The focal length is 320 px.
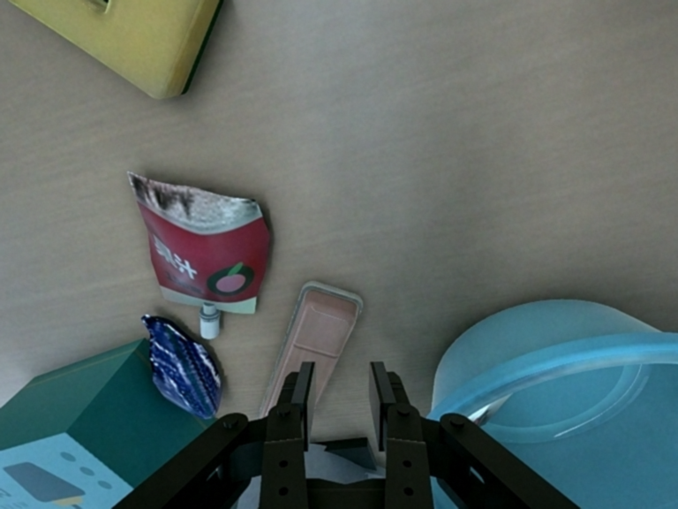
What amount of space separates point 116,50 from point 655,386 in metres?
0.440

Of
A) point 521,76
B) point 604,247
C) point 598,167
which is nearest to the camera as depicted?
point 521,76

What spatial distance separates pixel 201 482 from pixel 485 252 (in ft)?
0.699

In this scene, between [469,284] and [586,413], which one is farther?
[586,413]

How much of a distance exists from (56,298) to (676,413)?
1.703 ft

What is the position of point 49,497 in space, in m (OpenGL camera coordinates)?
(-0.234, -0.197, -0.262)

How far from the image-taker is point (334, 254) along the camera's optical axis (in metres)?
0.243

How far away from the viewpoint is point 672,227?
0.217m

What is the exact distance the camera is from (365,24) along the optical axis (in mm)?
175

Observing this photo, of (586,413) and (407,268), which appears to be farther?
(586,413)

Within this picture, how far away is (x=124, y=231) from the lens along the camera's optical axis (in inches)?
9.67

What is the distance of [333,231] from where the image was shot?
0.769ft

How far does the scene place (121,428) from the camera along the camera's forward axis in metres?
0.251

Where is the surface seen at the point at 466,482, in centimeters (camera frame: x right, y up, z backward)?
(4.5, -8.1, -11.5)

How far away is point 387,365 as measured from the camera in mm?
295

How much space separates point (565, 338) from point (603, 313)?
0.050m

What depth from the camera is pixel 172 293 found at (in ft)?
0.856

